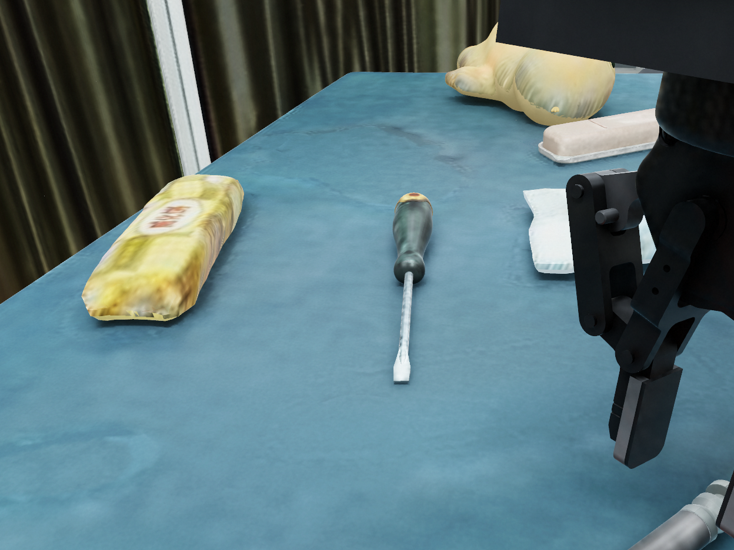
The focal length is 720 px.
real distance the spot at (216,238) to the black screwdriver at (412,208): 14.0 centimetres
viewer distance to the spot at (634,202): 25.2 centimetres
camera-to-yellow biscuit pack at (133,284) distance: 45.3 centimetres
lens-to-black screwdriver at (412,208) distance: 51.6 centimetres
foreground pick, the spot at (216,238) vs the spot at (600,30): the spot at (600,30)
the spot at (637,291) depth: 24.1 centimetres
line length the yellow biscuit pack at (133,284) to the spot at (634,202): 31.3 centimetres
